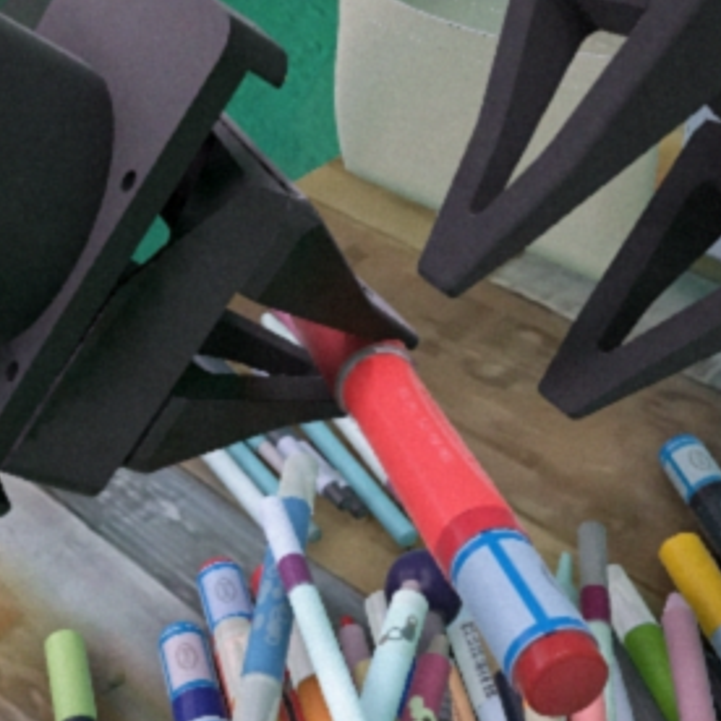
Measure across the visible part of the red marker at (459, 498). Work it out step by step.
True size ≈ 1.7 cm
Endpoints: (415, 527), (490, 478)
Size in pixels = sqrt((490 - 415)^2 + (527 - 478)^2) = 90 px
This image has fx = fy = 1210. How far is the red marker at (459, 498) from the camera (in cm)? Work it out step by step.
Distance = focal length * true size / size in pixels = 1210 * 1.7 / 90 = 22.9 cm
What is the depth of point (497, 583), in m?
0.201
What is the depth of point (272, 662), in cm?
34.6
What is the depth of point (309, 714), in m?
0.350
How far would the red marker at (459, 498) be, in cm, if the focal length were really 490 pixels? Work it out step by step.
Distance = focal length * true size / size in pixels = 490 * 1.7 / 90 = 9.3 cm
